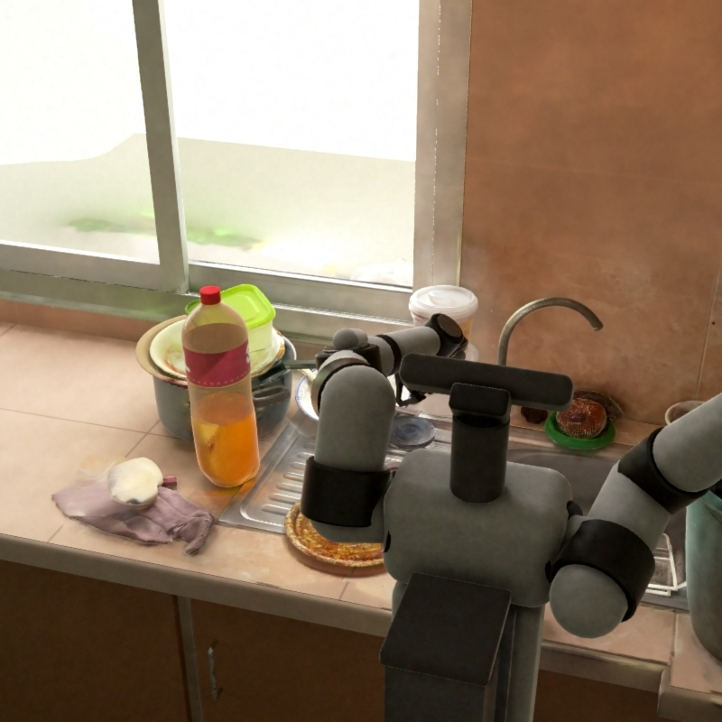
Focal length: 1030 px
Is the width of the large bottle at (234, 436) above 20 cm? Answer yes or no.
No
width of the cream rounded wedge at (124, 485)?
Probably around 9 cm.
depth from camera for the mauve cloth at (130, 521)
Looks like 167 cm.
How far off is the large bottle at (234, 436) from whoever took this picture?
It's about 170 cm away.
